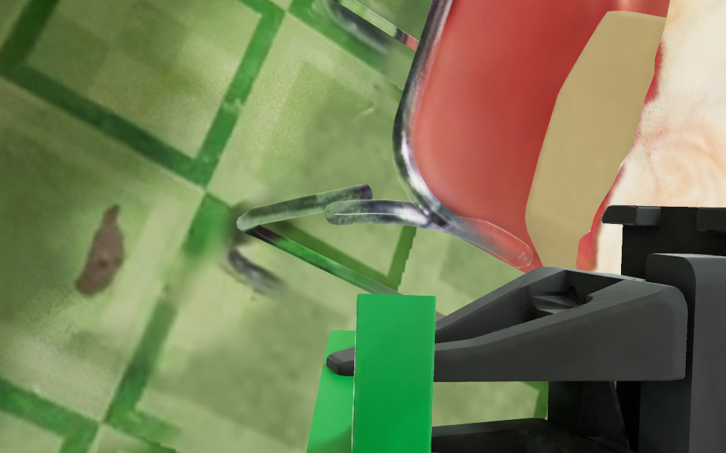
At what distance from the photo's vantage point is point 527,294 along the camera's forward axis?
24.8 cm

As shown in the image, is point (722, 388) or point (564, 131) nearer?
point (722, 388)

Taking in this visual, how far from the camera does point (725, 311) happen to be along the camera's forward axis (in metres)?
0.206

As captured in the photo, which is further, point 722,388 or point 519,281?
point 519,281

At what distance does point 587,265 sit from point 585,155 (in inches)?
8.72

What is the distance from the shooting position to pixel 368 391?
133 millimetres

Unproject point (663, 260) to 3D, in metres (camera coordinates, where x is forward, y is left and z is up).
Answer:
(0.215, -0.071, -0.008)

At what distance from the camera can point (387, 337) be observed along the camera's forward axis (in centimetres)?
13.2

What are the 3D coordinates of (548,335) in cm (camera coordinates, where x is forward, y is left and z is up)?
(20.5, -4.1, -2.4)

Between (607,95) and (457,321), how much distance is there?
0.571 meters

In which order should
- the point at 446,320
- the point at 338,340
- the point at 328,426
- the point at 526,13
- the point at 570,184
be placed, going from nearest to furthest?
the point at 328,426, the point at 446,320, the point at 338,340, the point at 570,184, the point at 526,13

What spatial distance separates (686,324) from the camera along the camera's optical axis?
7.97 inches

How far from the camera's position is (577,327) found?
0.204m

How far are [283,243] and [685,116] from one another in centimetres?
69.0

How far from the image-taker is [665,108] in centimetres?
55.9

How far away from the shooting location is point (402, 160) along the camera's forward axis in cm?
76.9

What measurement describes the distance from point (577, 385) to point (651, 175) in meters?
0.310
